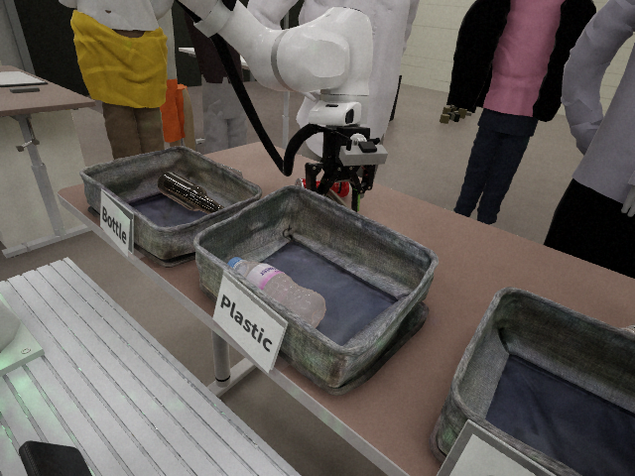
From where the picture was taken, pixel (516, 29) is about 2007 mm away.
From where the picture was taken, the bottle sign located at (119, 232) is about 608 mm away.
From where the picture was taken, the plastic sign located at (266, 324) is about 424 mm away.
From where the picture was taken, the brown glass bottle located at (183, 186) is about 728 mm away.
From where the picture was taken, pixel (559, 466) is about 288 mm away.
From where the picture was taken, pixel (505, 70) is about 2111 mm away.
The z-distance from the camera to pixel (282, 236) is 669 mm.
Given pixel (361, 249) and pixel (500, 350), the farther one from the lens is pixel (361, 249).
